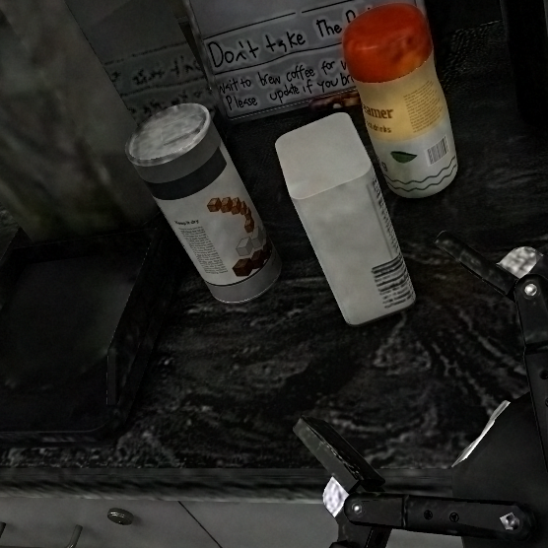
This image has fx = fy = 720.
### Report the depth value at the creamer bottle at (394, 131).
about 64.8 cm

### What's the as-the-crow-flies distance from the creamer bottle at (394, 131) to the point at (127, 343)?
about 30.8 cm

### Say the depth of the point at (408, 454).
about 52.4 cm

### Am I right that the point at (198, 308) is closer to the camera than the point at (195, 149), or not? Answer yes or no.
no

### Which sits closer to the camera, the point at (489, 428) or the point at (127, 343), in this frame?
the point at (489, 428)

